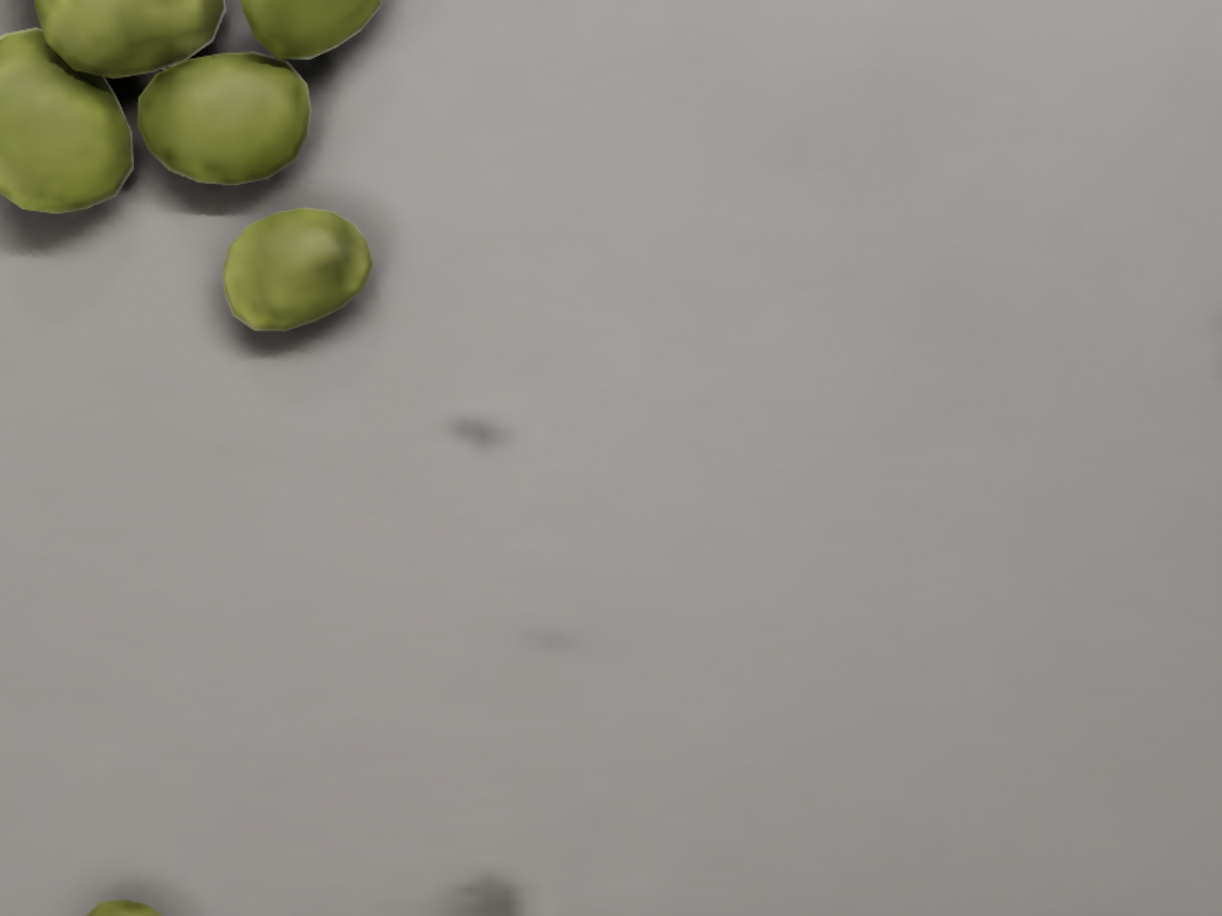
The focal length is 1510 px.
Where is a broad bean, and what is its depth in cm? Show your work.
Pixel: (274, 255)
Edges: (223, 290), (368, 242)
Apparent span = sqrt((368 - 223)**2 + (290 - 242)**2) = 153 px
Real span ~ 1.9 cm
Depth = focal length * real span / apparent span = 1510 * 1.9 / 153 = 18.8 cm
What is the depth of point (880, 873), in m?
0.192
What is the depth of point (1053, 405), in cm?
19.8
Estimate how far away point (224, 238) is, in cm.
19.9
